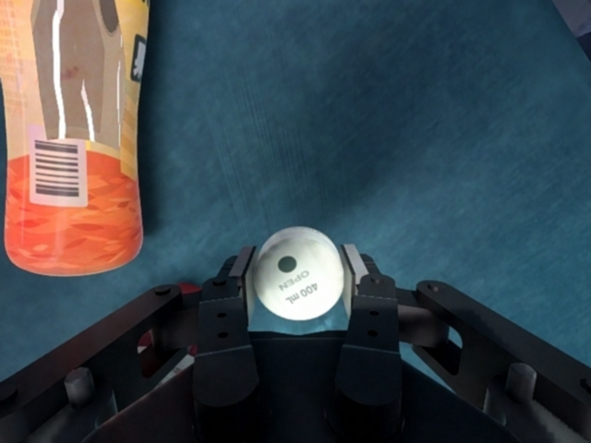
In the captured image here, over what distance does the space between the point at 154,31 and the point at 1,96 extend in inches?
4.21

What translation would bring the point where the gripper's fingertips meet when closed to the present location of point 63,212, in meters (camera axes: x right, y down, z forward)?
(-0.116, -0.027, 0.003)

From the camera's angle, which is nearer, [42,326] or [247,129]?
[247,129]

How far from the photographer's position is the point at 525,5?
18.6cm

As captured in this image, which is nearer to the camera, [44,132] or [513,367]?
[513,367]

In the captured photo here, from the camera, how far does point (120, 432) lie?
0.060 meters

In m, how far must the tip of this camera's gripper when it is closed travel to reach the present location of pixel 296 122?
0.099

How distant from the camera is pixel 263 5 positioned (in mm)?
188

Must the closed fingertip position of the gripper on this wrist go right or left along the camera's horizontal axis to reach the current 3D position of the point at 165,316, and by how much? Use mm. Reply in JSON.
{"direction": "left", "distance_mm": 43}

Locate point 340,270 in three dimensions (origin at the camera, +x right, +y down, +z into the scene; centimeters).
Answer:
(2.0, 2.2, 14.2)

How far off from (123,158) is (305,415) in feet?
0.532

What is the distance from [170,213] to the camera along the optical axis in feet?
0.735

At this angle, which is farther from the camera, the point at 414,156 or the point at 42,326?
the point at 42,326

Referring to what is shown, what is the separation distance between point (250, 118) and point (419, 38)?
0.111 m

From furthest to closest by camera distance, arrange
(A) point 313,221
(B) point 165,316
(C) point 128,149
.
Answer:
(A) point 313,221 > (C) point 128,149 > (B) point 165,316

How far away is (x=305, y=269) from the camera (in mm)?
142

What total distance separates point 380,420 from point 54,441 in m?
0.065

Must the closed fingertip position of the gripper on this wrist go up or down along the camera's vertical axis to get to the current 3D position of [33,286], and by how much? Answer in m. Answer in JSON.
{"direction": "down", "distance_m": 0.026}

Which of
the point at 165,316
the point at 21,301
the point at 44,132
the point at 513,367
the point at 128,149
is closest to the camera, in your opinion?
the point at 513,367

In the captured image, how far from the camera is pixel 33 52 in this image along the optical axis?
0.454 ft

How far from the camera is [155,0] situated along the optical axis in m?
0.188

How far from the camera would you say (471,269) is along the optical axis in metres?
0.233

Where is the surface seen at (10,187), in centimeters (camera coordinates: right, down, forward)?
(-14.0, -1.7, 16.0)

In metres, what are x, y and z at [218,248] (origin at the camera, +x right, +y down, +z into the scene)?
(-0.055, 0.019, 0.231)

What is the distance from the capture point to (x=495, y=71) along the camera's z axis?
0.196 m

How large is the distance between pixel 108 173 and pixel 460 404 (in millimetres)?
176

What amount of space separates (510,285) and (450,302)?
0.575 feet
